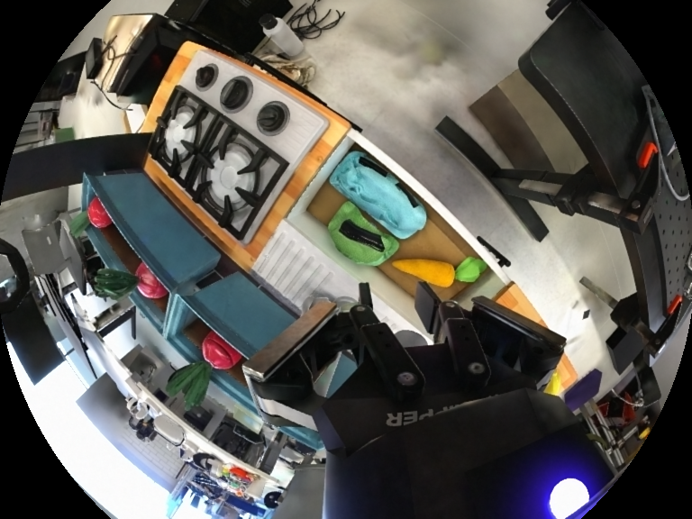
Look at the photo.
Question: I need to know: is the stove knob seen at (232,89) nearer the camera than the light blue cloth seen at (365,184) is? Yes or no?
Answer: yes

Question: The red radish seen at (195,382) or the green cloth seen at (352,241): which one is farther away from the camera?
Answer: the green cloth

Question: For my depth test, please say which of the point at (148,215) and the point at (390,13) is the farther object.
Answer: the point at (390,13)

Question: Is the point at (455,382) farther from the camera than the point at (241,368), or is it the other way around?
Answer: the point at (241,368)

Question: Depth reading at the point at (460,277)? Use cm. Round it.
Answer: 38 cm

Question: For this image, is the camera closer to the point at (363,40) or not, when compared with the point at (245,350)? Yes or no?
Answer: no

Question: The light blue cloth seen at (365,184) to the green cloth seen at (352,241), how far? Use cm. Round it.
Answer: 9 cm

